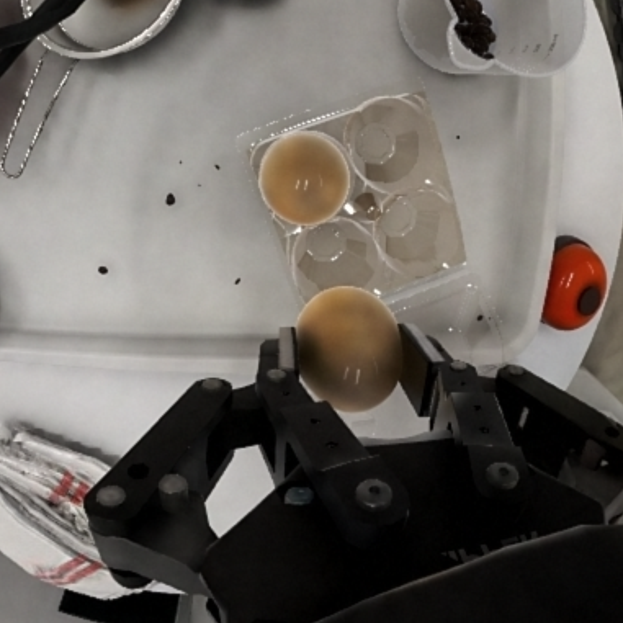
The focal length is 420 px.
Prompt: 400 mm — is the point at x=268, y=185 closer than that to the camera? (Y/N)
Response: Y.

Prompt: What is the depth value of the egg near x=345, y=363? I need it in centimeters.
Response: 14.5 cm.

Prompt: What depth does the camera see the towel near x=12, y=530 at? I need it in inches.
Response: 10.2 in.

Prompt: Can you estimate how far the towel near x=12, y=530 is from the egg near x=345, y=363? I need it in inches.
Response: 13.1 in.

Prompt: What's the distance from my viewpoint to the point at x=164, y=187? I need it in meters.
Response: 0.230 m.

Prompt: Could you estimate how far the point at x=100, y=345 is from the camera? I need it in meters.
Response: 0.256 m.

